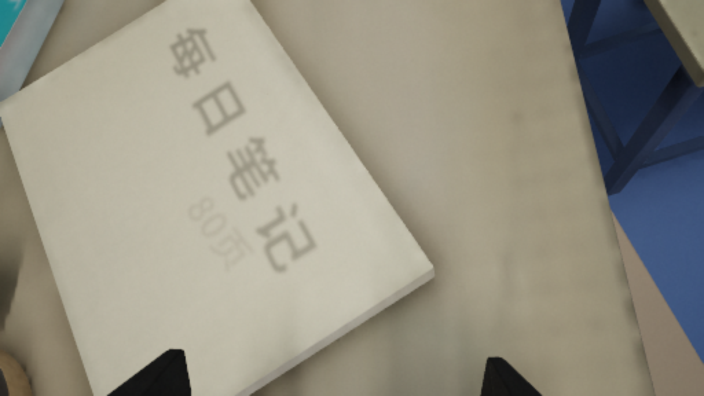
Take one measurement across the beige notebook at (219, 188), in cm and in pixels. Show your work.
Real span ≈ 13.8 cm
Endpoints: (59, 290), (331, 117)
Span in the image = √((331 − 59)² + (290 − 117)²) = 322 px
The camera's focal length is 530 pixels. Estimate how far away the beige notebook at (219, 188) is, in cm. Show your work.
Distance = focal length × real span / span in the image = 530 × 13.8 / 322 = 22.7 cm
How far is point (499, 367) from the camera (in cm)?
9.9
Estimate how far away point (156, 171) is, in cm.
23.8
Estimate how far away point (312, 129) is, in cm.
23.1
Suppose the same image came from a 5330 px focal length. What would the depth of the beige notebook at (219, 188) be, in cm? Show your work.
Distance = focal length × real span / span in the image = 5330 × 13.8 / 322 = 228.4 cm
